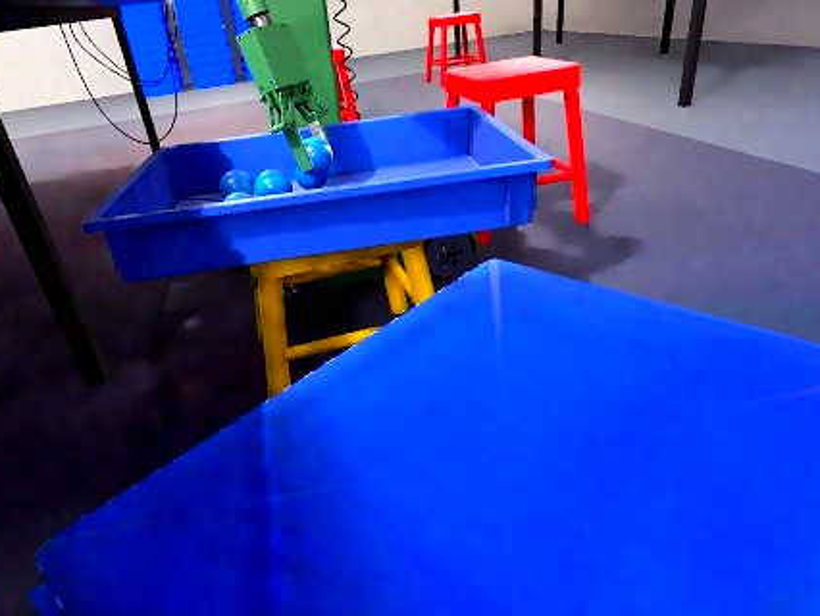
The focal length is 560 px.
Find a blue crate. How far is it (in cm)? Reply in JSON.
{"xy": [453, 154], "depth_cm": 113.0}
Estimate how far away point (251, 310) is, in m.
1.414
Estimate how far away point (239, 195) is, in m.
0.872
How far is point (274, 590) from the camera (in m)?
0.362
